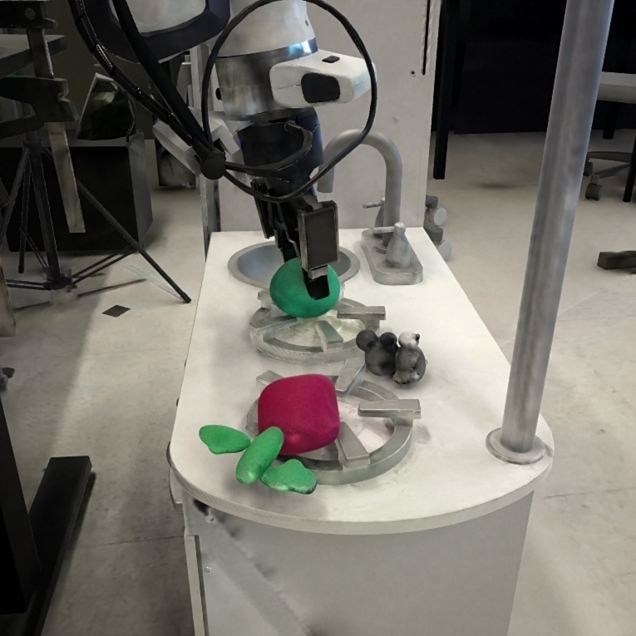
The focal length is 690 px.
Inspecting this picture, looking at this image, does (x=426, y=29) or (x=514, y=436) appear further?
(x=426, y=29)

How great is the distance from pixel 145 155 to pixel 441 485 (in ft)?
6.529

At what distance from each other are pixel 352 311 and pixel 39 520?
25.78 inches

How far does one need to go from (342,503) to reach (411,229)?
1.904 ft

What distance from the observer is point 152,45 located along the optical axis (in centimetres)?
50.9

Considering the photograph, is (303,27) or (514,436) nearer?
(514,436)

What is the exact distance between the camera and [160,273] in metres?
1.765

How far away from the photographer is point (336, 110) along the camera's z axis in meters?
0.905

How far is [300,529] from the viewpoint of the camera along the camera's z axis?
18.25 inches

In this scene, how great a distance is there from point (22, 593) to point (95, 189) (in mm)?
1405

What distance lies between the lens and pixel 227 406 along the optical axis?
1.890ft

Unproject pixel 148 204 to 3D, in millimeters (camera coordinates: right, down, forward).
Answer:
(-567, -381, 2290)

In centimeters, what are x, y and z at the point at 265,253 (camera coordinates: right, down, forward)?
(-7.0, -8.7, 91.5)

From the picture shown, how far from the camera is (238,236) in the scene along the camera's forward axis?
95.0 centimetres

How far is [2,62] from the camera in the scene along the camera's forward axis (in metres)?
0.645

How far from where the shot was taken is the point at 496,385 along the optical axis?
0.607 meters

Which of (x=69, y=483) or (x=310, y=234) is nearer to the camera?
(x=310, y=234)
